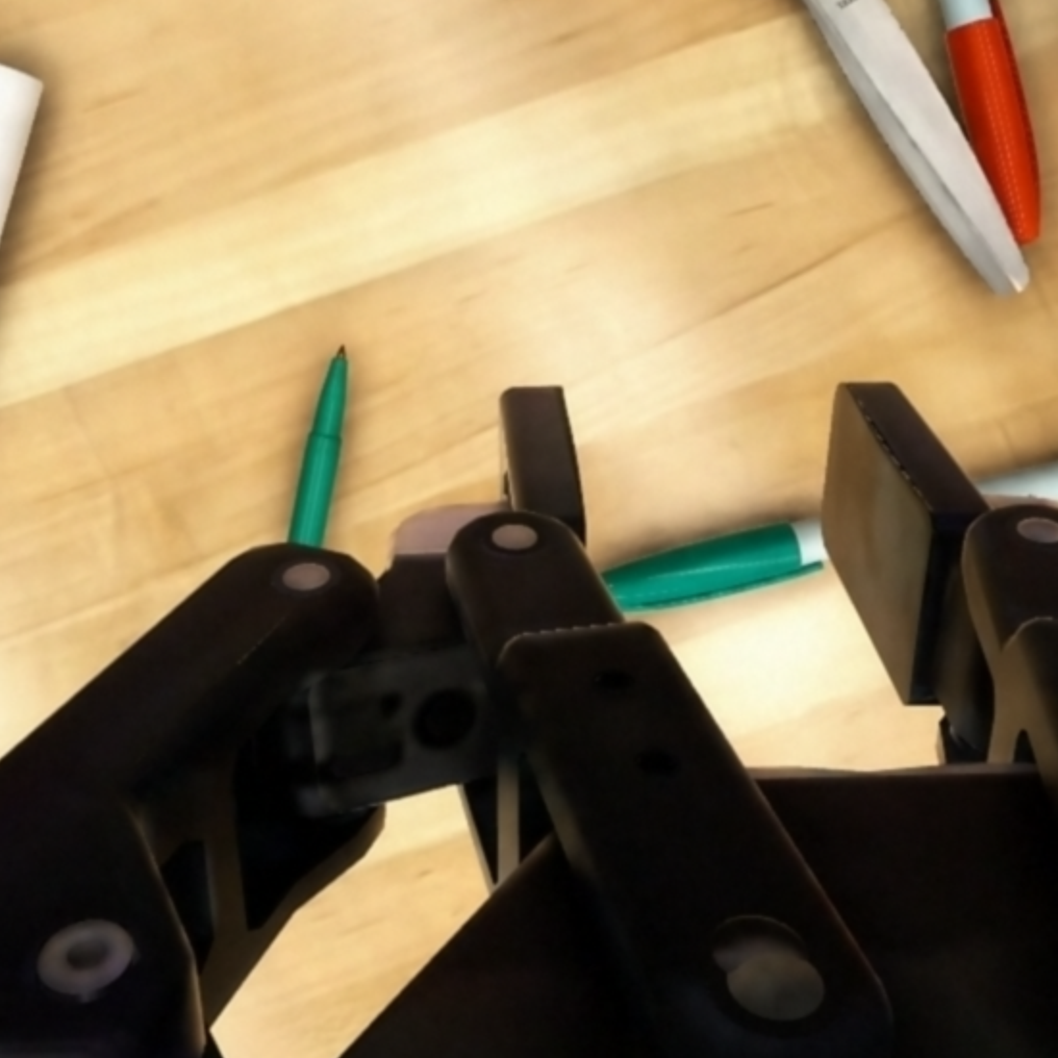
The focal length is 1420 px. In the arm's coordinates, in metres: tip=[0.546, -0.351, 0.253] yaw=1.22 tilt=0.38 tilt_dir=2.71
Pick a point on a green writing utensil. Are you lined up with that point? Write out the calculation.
Green writing utensil: at (312, 468)
Where the gripper would land: (553, 414)
Offset right in the image ≈ -0.057 m
Offset up in the image ≈ -0.011 m
Image right, in the arm's axes = (cos(yaw), sin(yaw)) = (cos(1.22), sin(1.22)) = (0.344, 0.939)
Image up, in the arm's axes = (-sin(yaw), cos(yaw)) = (-0.939, 0.344)
Move = offset right × image right + offset up × image up = -0.057 × (0.344, 0.939) + (-0.011) × (-0.939, 0.344) = (-0.009, -0.057) m
Goal = tip + move = (0.546, -0.351) + (-0.009, -0.057) = (0.537, -0.408) m
Length of the move = √((-0.009)² + (-0.057)²) = 0.058 m
Lined up (within 0.02 m)? 0.058 ≥ 0.02, so no
